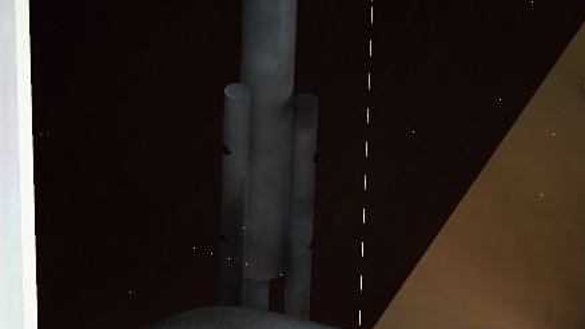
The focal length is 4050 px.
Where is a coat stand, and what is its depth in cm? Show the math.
Pixel: (283, 147)
Edges: (223, 158), (316, 160)
Apparent size = √((316 − 223)² + (160 − 158)²) = 93 px
True size ≈ 7.1 cm
Distance = focal length × true size ÷ apparent size = 4050 × 7.1 ÷ 93 = 309.2 cm
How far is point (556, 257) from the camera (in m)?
2.52
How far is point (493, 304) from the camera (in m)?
2.48
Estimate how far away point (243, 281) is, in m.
3.08
